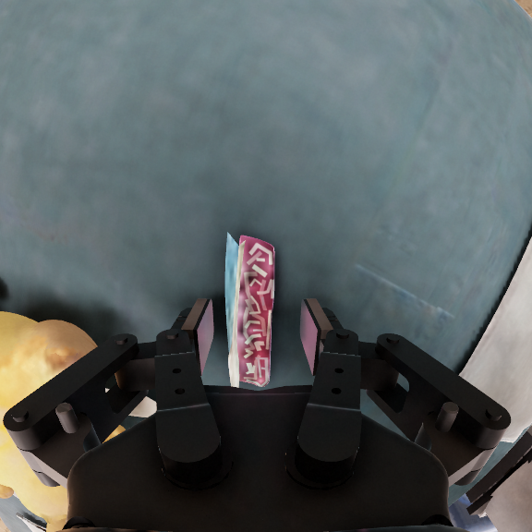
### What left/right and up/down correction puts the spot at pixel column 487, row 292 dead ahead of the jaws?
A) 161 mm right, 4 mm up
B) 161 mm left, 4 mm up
A)

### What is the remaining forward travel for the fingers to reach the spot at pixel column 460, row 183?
17 mm.

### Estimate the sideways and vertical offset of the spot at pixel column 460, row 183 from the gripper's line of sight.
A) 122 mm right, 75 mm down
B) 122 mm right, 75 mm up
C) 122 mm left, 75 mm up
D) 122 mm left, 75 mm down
B)

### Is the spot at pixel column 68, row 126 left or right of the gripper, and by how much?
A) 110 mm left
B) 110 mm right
A)

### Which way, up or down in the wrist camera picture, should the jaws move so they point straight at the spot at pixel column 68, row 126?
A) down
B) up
B)

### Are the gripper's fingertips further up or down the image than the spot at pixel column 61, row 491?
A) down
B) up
B)

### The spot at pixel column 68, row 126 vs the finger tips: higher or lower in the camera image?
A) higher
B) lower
A)

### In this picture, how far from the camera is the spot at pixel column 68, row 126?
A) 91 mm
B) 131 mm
B)

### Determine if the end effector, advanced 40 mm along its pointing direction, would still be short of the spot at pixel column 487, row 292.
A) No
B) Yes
A)

